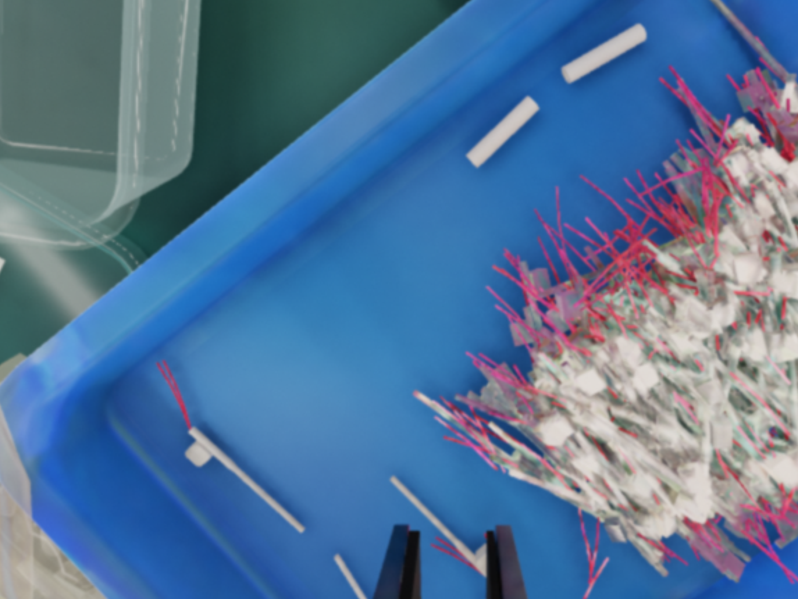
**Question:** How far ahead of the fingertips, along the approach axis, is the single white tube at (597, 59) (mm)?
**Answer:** 66 mm

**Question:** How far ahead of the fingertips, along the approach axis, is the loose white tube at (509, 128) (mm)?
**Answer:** 65 mm

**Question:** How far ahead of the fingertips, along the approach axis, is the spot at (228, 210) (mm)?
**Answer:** 36 mm

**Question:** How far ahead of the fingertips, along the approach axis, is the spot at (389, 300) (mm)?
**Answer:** 70 mm

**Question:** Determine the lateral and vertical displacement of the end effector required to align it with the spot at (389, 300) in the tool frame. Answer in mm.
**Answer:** Left: 26 mm, up: 56 mm

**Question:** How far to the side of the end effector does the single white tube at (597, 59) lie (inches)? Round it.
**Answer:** Right: 2 in

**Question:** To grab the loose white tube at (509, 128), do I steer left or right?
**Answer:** Right

